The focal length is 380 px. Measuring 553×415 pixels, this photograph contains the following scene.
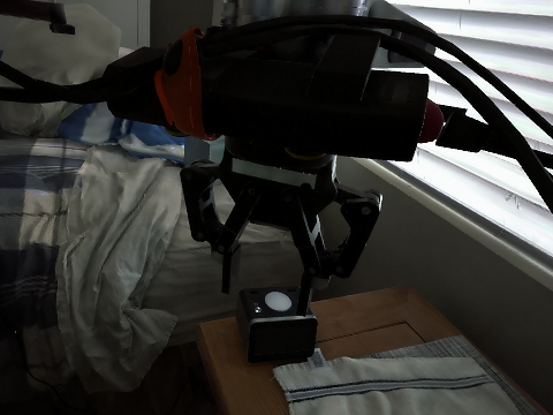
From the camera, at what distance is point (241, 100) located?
147mm

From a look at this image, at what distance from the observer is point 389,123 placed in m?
0.134

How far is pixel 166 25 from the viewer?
1.923 metres

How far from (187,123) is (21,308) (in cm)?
68.6

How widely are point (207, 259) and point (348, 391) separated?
1.383 feet

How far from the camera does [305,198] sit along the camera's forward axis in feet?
0.830

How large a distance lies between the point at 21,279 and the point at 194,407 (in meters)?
0.649

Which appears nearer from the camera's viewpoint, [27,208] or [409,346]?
[409,346]

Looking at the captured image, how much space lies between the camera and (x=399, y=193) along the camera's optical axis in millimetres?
883

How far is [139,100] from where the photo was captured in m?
0.161

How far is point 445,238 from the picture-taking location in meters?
0.781

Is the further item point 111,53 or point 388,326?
point 111,53

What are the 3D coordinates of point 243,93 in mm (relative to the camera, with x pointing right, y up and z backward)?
(-13, 44, -149)

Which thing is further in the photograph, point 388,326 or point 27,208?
point 27,208

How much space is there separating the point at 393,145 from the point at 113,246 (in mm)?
664

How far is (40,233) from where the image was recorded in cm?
68.0

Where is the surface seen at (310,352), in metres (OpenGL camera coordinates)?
(0.047, -0.204, -0.545)

